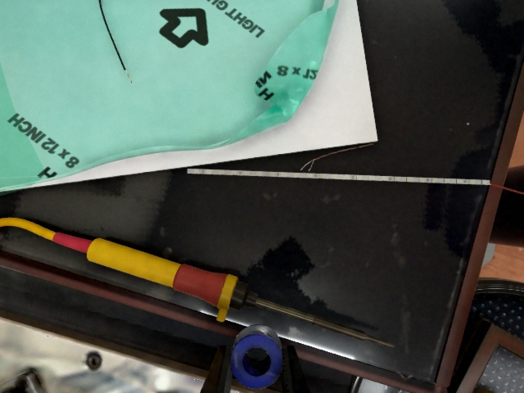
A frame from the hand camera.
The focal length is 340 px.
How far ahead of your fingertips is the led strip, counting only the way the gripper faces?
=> Approx. 3.2 cm.
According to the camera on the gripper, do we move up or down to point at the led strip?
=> Up.
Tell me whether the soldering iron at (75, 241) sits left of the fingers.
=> Yep.
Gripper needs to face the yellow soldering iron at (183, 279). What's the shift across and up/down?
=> Left 4.4 cm / up 4.8 cm.
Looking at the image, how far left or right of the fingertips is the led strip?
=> Right 9.6 cm.
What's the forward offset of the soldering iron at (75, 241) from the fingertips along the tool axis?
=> Approx. 1.8 cm.
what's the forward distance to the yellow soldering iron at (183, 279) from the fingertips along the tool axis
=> Approx. 0.9 cm.
